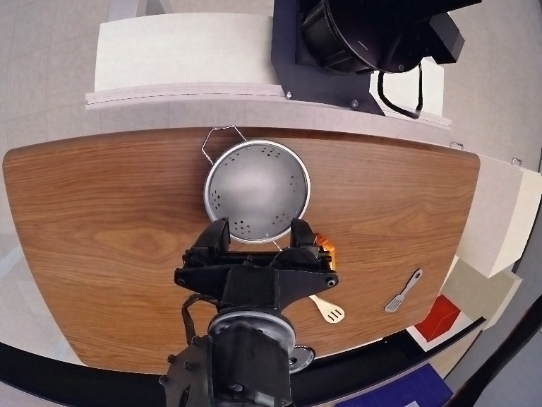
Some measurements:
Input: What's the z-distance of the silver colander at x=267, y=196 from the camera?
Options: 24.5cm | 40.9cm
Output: 24.5cm
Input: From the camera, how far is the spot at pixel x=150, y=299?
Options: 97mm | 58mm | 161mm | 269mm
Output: 269mm
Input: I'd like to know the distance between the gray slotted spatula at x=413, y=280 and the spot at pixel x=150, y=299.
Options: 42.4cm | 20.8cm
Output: 42.4cm
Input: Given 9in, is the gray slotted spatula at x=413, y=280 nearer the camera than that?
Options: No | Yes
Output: No
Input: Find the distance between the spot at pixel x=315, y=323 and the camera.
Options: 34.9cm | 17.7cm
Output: 34.9cm
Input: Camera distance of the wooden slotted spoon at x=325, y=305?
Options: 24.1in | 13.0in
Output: 13.0in
